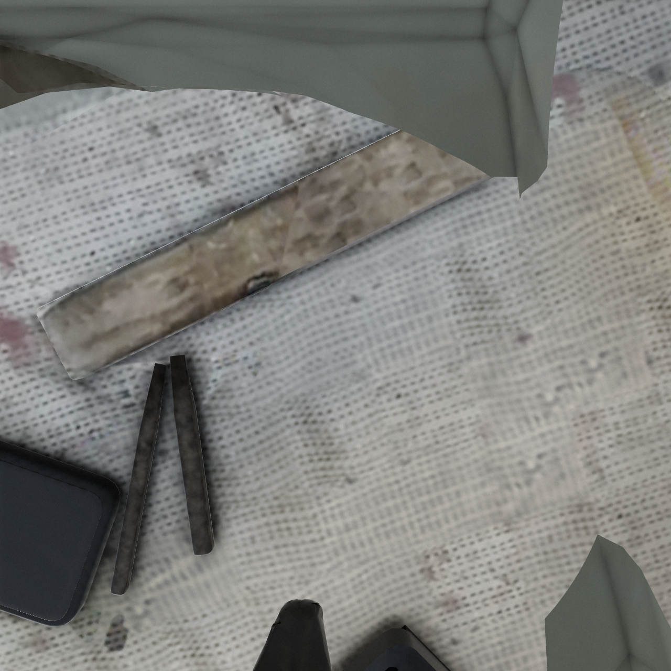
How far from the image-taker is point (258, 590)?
0.211 meters

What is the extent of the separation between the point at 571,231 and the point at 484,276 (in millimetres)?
47

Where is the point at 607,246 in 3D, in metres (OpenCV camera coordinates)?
(0.131, -0.043, 0.205)

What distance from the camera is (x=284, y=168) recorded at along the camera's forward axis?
201 millimetres

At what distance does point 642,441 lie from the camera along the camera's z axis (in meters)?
0.210

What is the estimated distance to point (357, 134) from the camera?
201 millimetres

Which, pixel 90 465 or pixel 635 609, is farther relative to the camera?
pixel 90 465

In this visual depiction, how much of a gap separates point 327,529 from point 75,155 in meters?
0.215

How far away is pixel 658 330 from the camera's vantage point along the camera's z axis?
0.682 feet

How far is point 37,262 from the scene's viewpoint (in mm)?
202

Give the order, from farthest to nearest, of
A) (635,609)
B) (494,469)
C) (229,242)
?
(494,469) → (229,242) → (635,609)

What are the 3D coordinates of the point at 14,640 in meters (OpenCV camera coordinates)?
(-0.158, 0.150, 0.211)

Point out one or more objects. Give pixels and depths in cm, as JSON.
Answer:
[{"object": "mottled wooden plank", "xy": [278, 246], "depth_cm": 19.0}, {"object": "slim dark punch", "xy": [138, 508], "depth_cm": 20.0}, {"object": "thin dark bar", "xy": [183, 400], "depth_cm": 19.6}]

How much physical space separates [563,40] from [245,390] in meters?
0.223

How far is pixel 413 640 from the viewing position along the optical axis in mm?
199

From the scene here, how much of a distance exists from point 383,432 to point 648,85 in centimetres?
20.7

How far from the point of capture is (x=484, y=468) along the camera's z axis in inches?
8.26

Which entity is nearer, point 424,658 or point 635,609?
point 635,609
